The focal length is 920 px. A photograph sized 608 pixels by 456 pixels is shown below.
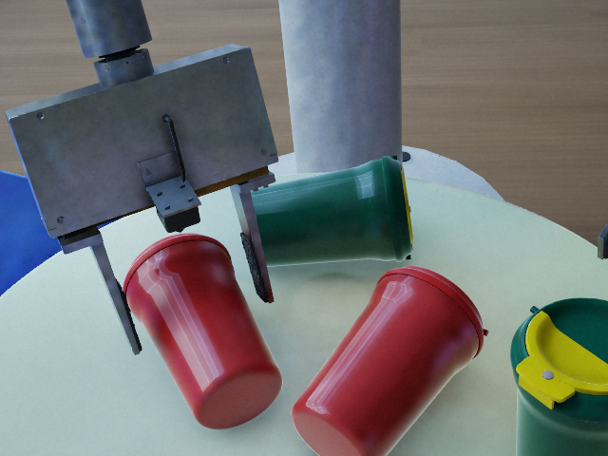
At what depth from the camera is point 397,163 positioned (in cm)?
75.3

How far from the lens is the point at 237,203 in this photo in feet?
2.20

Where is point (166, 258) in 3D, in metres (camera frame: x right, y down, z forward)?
(-0.101, 0.023, 0.677)

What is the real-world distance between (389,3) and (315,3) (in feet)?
0.32

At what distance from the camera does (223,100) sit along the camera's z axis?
62.3 cm

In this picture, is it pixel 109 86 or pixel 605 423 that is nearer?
pixel 605 423

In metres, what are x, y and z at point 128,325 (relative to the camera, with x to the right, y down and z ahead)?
(-0.123, 0.068, 0.645)

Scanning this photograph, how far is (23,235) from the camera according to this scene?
3.150ft

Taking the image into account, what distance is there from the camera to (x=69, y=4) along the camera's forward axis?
0.59 m

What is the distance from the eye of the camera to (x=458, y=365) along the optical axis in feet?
2.09

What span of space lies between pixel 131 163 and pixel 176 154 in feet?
0.10

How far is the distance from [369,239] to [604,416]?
0.29 metres

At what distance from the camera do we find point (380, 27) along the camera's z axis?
116.4 centimetres

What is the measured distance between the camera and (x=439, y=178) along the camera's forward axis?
1553 millimetres

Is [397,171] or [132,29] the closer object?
[132,29]

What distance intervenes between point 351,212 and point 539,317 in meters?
0.23

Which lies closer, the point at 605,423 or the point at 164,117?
the point at 605,423
